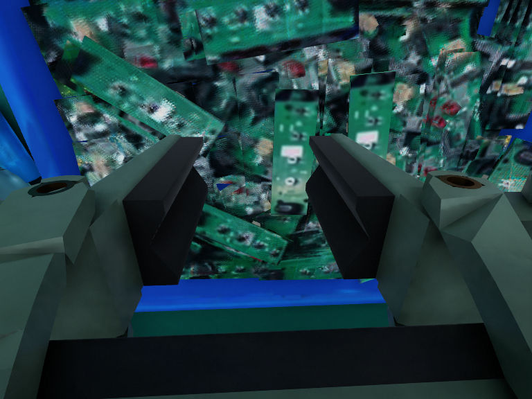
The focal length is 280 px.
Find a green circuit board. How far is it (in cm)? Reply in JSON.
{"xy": [296, 143], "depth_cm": 17.4}
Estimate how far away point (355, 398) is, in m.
0.02
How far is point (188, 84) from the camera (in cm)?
16.3
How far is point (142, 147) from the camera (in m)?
0.18
